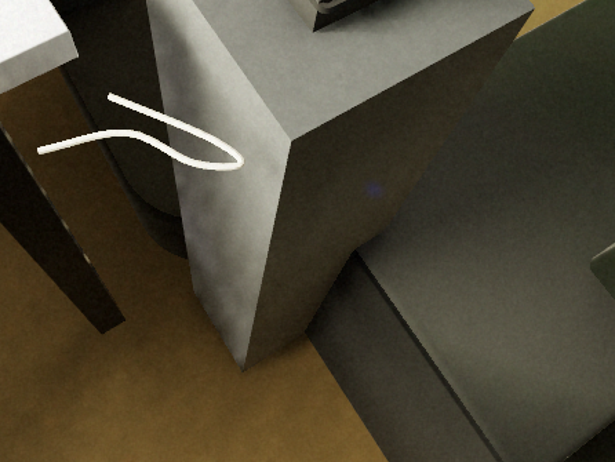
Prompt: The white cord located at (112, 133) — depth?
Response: 30.1cm

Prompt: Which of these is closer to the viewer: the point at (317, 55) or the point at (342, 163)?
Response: the point at (317, 55)

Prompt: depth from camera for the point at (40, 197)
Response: 52.6cm

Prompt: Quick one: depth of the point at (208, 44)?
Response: 31.2cm

